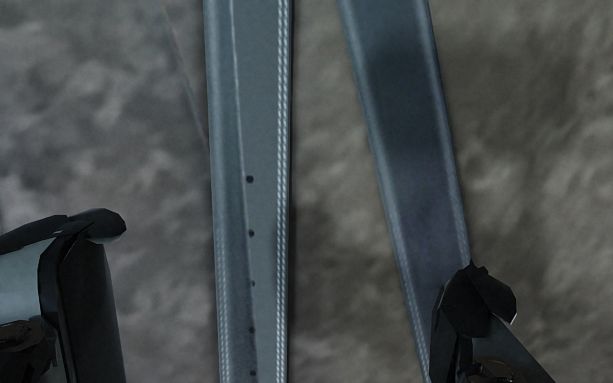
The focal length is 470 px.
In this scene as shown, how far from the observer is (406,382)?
0.24 meters

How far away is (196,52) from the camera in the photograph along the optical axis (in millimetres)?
194

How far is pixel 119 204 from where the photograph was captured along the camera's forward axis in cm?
21.7

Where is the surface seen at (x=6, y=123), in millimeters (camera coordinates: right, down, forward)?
(-130, -29, 205)

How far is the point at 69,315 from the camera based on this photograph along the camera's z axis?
0.09m

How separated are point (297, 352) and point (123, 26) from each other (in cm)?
17.2

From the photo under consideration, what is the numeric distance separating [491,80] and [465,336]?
0.13 m

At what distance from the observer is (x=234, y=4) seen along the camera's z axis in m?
0.18

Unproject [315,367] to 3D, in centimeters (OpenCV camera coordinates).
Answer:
(0.5, 9.1, 24.4)

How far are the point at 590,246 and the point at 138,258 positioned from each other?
8.42 inches

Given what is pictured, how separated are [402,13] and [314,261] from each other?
0.12 metres

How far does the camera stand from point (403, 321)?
233mm

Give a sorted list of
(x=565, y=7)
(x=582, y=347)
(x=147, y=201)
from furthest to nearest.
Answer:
(x=582, y=347), (x=147, y=201), (x=565, y=7)

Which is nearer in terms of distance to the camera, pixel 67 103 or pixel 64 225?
pixel 64 225

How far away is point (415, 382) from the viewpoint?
0.24 m

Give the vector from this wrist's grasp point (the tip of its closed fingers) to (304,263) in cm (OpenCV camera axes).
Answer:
(0.5, 0.8, 9.5)

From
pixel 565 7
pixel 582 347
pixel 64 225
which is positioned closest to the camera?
pixel 64 225

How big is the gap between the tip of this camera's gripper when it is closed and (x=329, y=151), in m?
0.09

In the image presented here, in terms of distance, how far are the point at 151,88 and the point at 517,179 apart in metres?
0.16

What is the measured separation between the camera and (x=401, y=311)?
0.23 m

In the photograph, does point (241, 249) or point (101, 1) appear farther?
point (241, 249)

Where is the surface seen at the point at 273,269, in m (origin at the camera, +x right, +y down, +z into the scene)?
(-0.016, 0.036, 0.222)

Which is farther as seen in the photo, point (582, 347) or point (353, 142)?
point (582, 347)

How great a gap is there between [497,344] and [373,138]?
120 mm

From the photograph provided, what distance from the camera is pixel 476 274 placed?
113 mm

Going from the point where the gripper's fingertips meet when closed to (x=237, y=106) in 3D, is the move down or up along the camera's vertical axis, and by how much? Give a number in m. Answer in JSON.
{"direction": "up", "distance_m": 0.062}

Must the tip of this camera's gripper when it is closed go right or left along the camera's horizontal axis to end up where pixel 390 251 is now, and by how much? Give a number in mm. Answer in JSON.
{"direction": "right", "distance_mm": 45}
